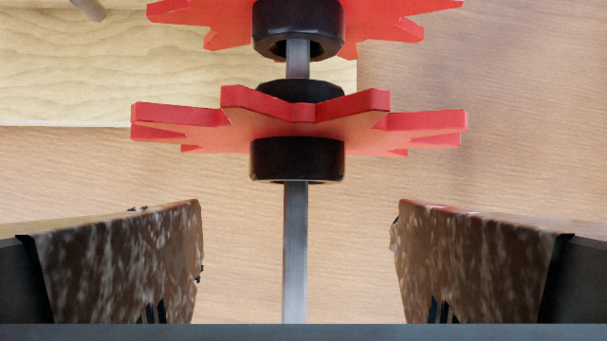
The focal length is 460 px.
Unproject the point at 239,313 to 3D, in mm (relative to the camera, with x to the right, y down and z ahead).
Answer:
(-25, 57, 182)

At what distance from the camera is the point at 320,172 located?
10.6cm

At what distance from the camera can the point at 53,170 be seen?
18.7 centimetres

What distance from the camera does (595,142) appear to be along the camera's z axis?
188mm

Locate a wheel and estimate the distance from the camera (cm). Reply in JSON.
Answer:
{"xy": [292, 135], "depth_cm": 10.5}

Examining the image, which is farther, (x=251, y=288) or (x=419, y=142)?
(x=251, y=288)

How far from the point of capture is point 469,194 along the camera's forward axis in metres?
0.186

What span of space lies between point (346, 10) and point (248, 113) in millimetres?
53

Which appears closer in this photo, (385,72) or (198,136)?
(198,136)

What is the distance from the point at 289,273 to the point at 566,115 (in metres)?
0.146

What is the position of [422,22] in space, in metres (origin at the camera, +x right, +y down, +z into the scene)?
(0.050, -0.063, 0.193)

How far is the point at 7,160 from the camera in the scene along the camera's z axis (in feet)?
0.614

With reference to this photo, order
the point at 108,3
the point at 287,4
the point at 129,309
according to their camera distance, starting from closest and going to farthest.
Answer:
the point at 129,309
the point at 287,4
the point at 108,3

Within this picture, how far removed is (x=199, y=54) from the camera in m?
0.179

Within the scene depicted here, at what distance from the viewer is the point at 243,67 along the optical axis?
0.178 meters

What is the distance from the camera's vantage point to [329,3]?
0.365 ft

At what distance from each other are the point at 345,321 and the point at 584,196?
4.32 inches

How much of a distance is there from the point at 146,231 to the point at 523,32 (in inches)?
7.17
